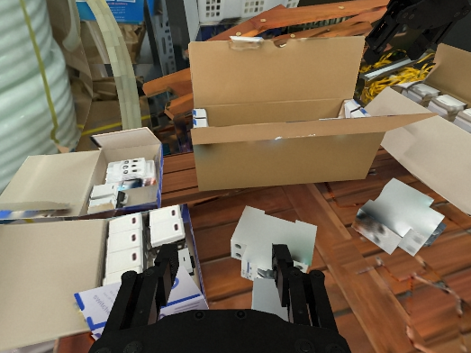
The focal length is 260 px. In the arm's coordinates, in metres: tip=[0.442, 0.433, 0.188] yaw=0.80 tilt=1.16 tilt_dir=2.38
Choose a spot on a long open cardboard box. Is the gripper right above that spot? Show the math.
Long open cardboard box: pixel (285, 135)
Going straight down, the gripper lands at: (229, 335)
Error right in the image: about 0.072 m
Error up in the image: about 0.193 m
Image right, in the arm's axes = (cos(yaw), sin(yaw)) = (cos(0.80), sin(0.80)) = (0.697, 0.717)
Image up, in the arm's axes = (-sin(yaw), cos(yaw)) = (-0.717, 0.697)
Move = error right * image right + error up * image up = 0.072 * (0.697, 0.717) + 0.193 * (-0.717, 0.697) = (-0.088, 0.186) m
Goal = tip + move = (0.442, 0.433) + (-0.088, 0.186) = (0.354, 0.619) m
Distance to move = sqrt((-0.088)^2 + 0.186^2) = 0.206 m
Lined up (within 0.02 m)? 0.206 >= 0.02, so no
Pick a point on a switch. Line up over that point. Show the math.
Switch: pixel (123, 260)
Going straight down, the gripper lands at: (229, 335)
Error right in the image: about -0.114 m
Error up in the image: about 0.057 m
Image right, in the arm's axes = (cos(yaw), sin(yaw)) = (cos(0.80), sin(0.80)) = (0.697, 0.717)
Image up, in the arm's axes = (-sin(yaw), cos(yaw)) = (-0.717, 0.697)
Move = error right * image right + error up * image up = -0.114 * (0.697, 0.717) + 0.057 * (-0.717, 0.697) = (-0.120, -0.042) m
Goal = tip + move = (0.442, 0.433) + (-0.120, -0.042) = (0.322, 0.391) m
Distance to move = sqrt((-0.120)^2 + (-0.042)^2) = 0.127 m
Lined up before the move (within 0.02 m)? 0.127 >= 0.02, so no
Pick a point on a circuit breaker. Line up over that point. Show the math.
Circuit breaker: pixel (406, 204)
Going straight down, the gripper lands at: (229, 335)
Error right in the image: about 0.230 m
Error up in the image: about 0.136 m
Image right, in the arm's axes = (cos(yaw), sin(yaw)) = (cos(0.80), sin(0.80)) = (0.697, 0.717)
Image up, in the arm's axes = (-sin(yaw), cos(yaw)) = (-0.717, 0.697)
Move = error right * image right + error up * image up = 0.230 * (0.697, 0.717) + 0.136 * (-0.717, 0.697) = (0.063, 0.260) m
Goal = tip + move = (0.442, 0.433) + (0.063, 0.260) = (0.505, 0.693) m
Distance to move = sqrt(0.063^2 + 0.260^2) = 0.268 m
Lined up before the move (within 0.02 m)? 0.268 >= 0.02, so no
